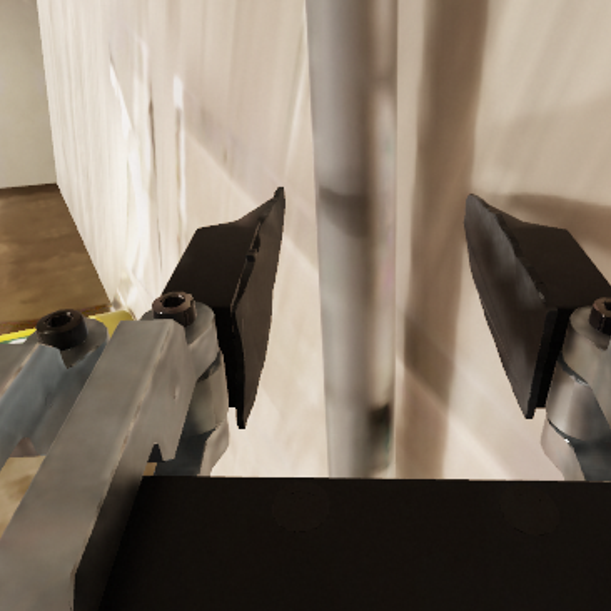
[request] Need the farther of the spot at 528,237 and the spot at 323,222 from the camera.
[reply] the spot at 323,222
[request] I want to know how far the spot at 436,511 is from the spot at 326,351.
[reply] 0.110 m
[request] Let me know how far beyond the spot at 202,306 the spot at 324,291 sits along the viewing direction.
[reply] 0.071 m
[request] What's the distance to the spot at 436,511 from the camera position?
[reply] 0.047 m
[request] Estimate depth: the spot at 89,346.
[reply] 0.069 m
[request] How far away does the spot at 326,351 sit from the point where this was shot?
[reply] 0.156 m
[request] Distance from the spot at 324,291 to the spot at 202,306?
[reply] 0.074 m
